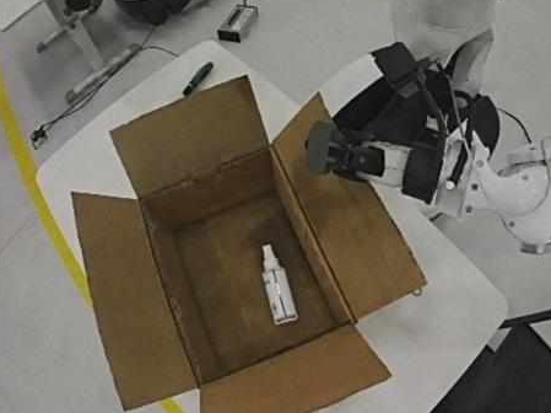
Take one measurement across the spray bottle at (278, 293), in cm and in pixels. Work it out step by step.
Physical size ≈ 9.4 cm
Edge pixels: (272, 268), (286, 321)
Apparent size = sqrt((286 - 272)^2 + (321 - 268)^2) = 55 px
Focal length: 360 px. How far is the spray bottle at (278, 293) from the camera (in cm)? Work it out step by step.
Distance = focal length * physical size / apparent size = 360 * 9.4 / 55 = 61.5 cm
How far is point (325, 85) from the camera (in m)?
1.158
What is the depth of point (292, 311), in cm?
58.6
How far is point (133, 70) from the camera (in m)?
1.604
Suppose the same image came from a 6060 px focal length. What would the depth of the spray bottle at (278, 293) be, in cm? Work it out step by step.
Distance = focal length * physical size / apparent size = 6060 * 9.4 / 55 = 1035.7 cm
